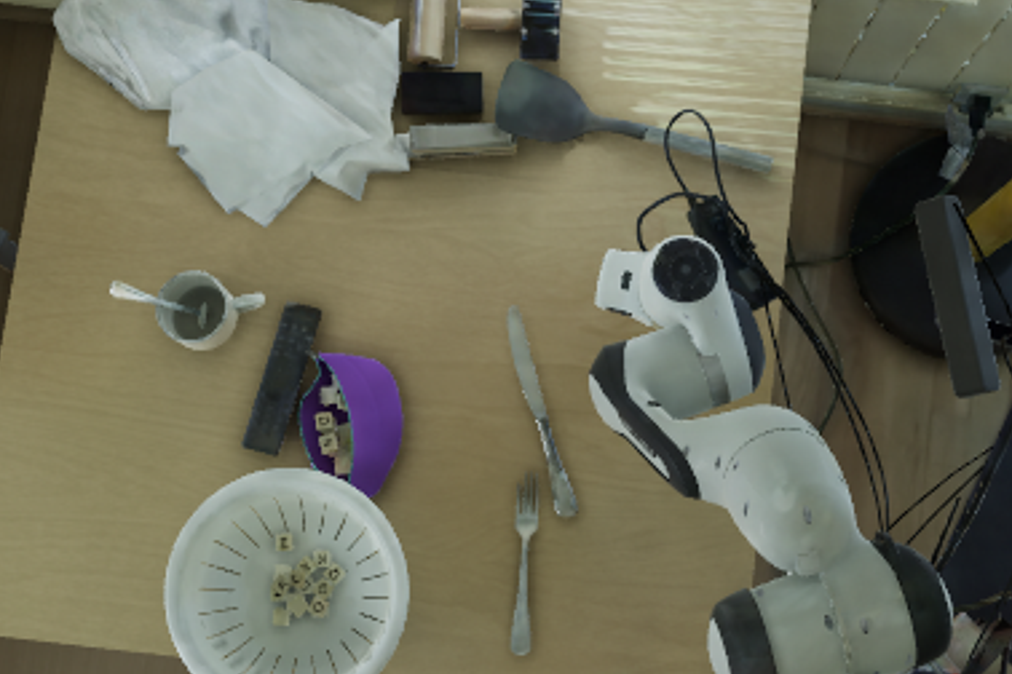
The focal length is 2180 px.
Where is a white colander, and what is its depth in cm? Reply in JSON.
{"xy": [183, 576], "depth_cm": 236.1}
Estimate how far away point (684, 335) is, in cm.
223.7
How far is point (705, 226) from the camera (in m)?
2.40
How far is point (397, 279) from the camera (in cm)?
258.7
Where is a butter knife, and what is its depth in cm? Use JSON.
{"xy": [518, 332], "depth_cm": 257.3}
